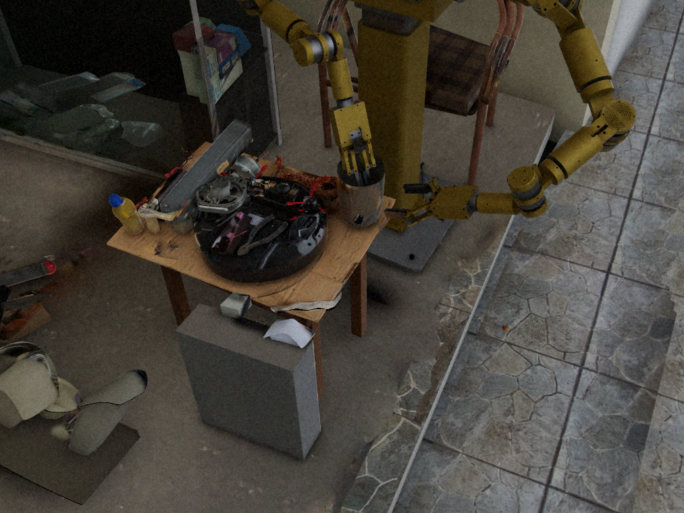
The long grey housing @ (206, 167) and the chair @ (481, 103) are 0.97 meters apart.
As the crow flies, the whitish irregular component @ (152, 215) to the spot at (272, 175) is 0.38 meters.
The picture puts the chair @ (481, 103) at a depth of 2.49 meters.
